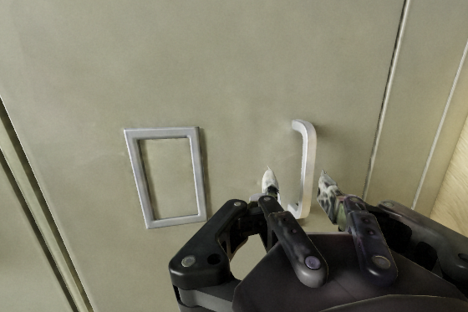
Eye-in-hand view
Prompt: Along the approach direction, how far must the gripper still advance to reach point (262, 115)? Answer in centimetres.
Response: 1.7

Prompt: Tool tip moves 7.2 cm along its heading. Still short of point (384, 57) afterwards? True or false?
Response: False

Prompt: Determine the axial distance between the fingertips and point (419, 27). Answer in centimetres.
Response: 5.7

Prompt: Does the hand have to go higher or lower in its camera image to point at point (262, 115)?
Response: up

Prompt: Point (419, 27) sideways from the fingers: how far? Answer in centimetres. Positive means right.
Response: +11.4

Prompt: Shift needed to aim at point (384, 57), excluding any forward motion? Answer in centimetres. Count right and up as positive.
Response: [+8.4, +9.6]

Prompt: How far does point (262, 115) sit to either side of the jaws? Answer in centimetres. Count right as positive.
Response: -2.9

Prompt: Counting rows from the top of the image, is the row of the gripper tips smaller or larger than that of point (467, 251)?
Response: Smaller

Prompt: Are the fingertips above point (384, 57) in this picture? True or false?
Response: False

